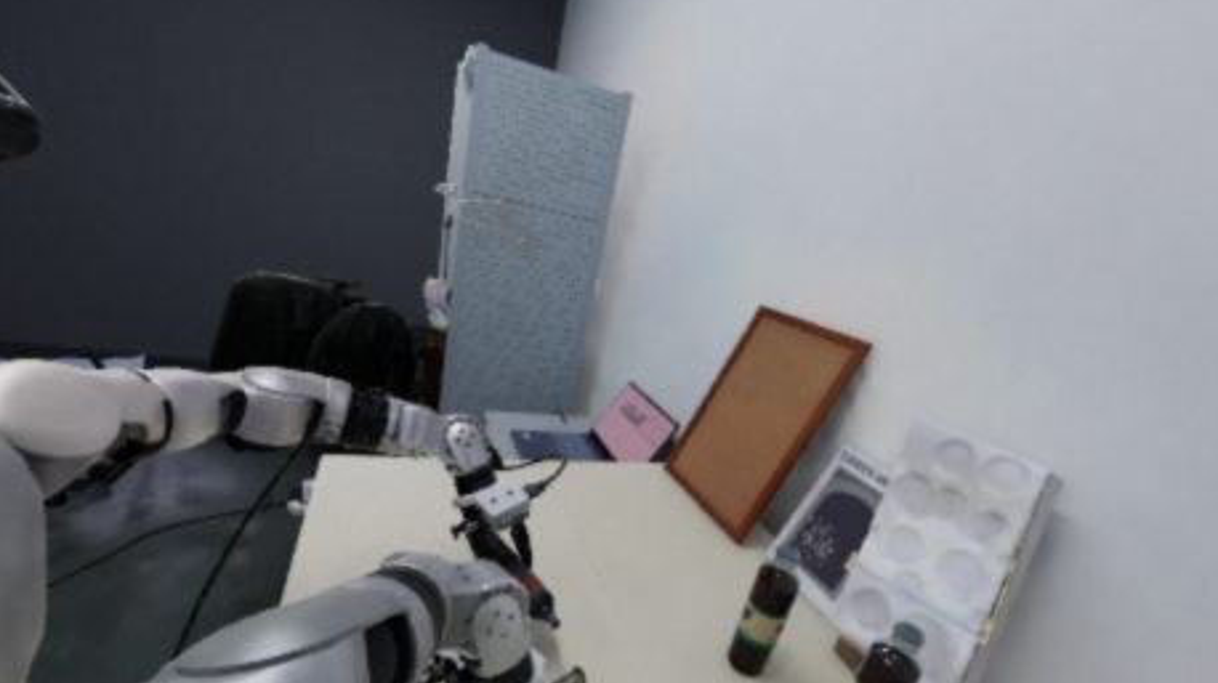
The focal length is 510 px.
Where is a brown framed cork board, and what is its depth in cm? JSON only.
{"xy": [724, 458], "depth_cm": 103.3}
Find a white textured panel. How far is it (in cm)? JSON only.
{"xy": [993, 514], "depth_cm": 59.1}
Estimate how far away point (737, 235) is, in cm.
124.2
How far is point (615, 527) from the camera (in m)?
0.900
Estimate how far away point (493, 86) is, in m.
1.549
